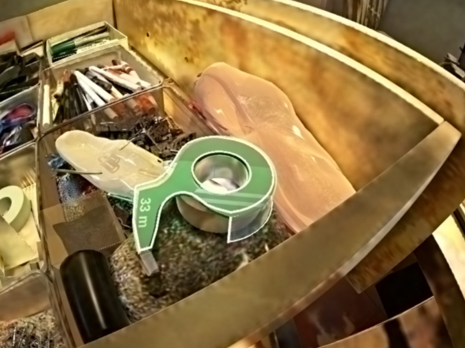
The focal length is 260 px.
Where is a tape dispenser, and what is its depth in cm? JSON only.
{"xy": [254, 188], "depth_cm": 13.2}
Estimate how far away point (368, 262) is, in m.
0.192
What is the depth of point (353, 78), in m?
0.131
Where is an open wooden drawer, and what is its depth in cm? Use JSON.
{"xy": [391, 141], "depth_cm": 12.5}
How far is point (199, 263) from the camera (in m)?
0.133
